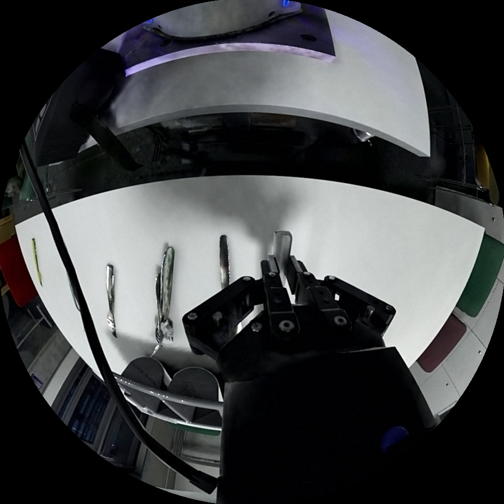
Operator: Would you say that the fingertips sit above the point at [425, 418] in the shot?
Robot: yes
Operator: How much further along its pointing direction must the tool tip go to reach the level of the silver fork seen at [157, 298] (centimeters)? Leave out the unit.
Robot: 2.2
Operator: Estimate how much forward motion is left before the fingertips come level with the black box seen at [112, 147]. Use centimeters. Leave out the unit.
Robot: 1.3
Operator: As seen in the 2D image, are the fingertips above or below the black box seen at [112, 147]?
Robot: below
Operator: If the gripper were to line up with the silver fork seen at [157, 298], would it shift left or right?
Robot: left
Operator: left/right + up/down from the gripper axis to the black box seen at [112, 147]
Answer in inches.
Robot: left: 7.4, up: 5.4
